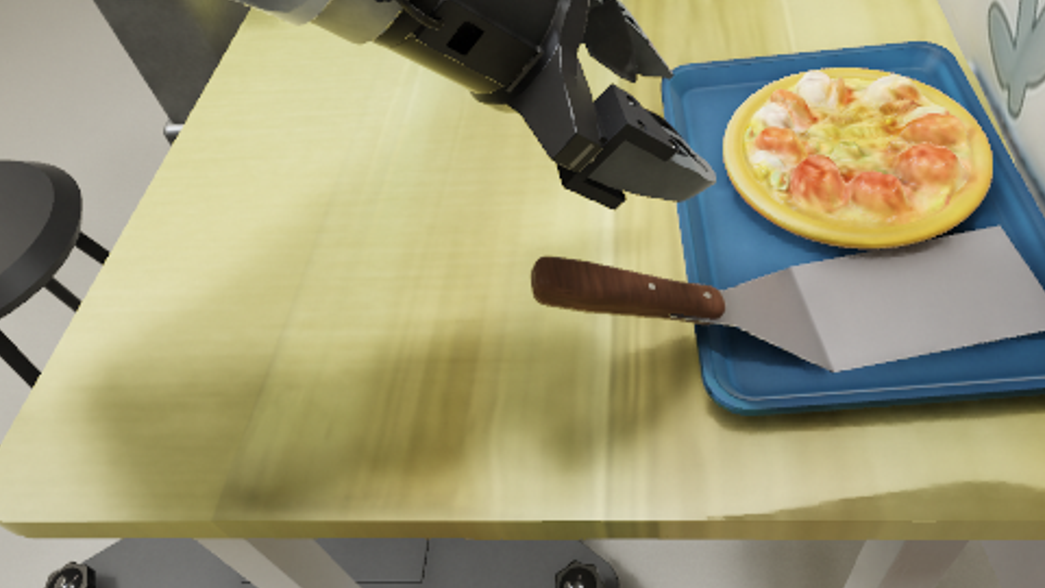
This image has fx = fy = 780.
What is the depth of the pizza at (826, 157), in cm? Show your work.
Real span ≈ 16.9 cm
Edges: (723, 157), (992, 157)
Span in pixels = 992 - 723 = 269 px
Distance from the camera = focal length × real span / span in pixels = 780 × 16.9 / 269 = 49.0 cm
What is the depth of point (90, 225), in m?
1.674
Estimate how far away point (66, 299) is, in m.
1.323
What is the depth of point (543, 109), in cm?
30.3
